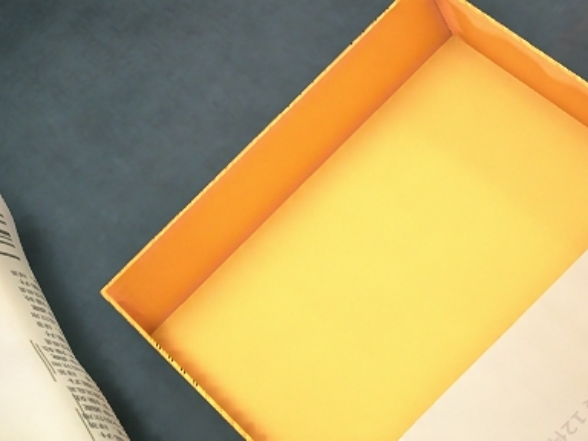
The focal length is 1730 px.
[request] Let me know the depth of the spot at pixel (248, 163).
(1) 50.8in (2) 25.6in
[reply] 2
[request] Give the depth of the spot at pixel (447, 239) relative to the camera.
(1) 14.1in (2) 25.1in
[reply] 2
[request] Depth to the spot at pixel (587, 55), please.
(1) 16.2in (2) 10.1in (3) 25.9in (4) 41.4in
[reply] 3
[request] How far is the spot at pixel (302, 334) from where the picture was taken?
(1) 25.2in (2) 13.7in
[reply] 1
[request] the camera and the spot at pixel (515, 121) less than 43in apart?
(1) No (2) Yes
[reply] 2
[request] Distance from camera to the spot at pixel (450, 51): does it exceed 50in?
(1) Yes (2) No
[reply] 2
